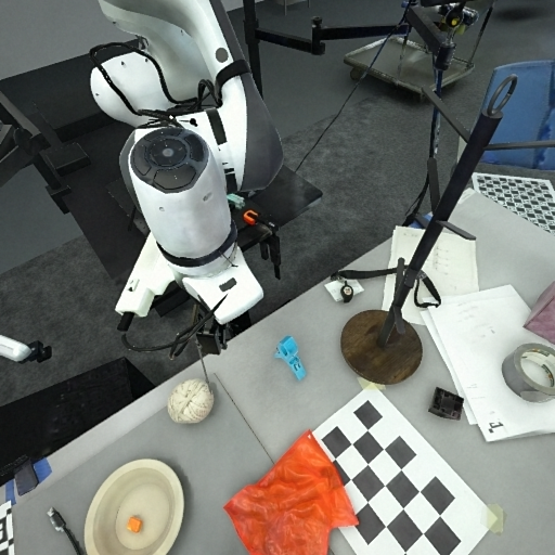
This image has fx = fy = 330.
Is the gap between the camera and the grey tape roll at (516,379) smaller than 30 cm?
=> Nope
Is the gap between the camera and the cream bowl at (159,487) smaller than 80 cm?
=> Yep
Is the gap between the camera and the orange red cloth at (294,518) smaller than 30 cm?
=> Nope
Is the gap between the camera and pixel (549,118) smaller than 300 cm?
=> Yep
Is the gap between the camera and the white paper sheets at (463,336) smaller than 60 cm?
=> Nope
